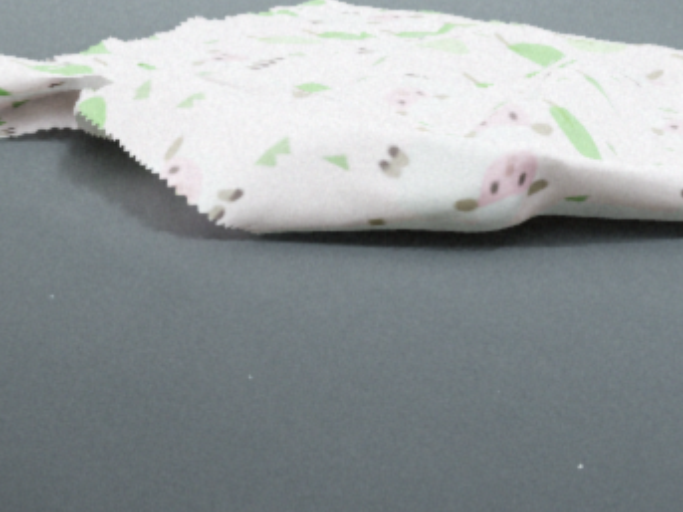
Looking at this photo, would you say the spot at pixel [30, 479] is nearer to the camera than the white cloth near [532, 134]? Yes
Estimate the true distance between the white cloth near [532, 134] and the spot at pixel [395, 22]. 22.1 centimeters
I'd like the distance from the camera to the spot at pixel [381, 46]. 62.6 centimeters
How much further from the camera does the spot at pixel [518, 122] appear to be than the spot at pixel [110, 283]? 6.7 centimeters
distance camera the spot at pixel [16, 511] 28.8 centimeters
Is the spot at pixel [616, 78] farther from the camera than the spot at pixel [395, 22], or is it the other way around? The spot at pixel [395, 22]
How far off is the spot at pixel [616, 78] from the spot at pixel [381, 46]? 9.1 centimeters
